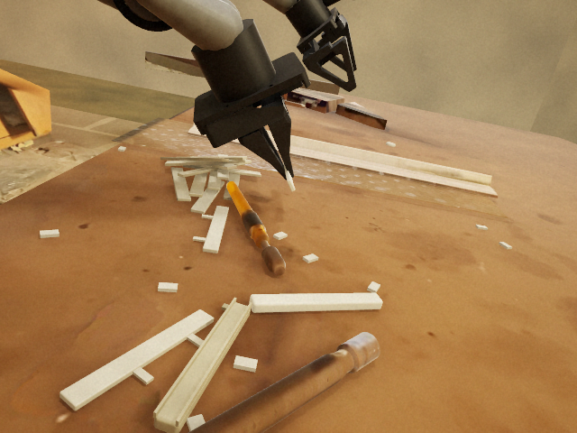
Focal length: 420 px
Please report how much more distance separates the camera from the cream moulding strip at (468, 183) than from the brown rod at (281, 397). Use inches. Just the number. 17.2
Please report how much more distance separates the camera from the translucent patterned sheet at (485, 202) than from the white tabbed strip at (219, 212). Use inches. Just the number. 7.4
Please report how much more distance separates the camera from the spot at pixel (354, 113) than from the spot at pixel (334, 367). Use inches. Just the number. 32.6
